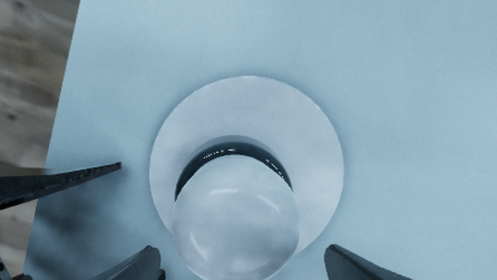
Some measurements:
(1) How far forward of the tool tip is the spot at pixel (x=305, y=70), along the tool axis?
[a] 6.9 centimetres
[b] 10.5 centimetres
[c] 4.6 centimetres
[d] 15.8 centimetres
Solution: [b] 10.5 centimetres
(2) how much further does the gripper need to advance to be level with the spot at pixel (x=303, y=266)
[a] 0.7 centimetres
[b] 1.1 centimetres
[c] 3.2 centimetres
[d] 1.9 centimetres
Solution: [c] 3.2 centimetres
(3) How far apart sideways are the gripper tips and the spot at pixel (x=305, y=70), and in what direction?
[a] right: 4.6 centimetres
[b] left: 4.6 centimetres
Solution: [a] right: 4.6 centimetres
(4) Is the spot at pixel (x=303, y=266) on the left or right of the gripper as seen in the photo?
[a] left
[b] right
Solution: [b] right
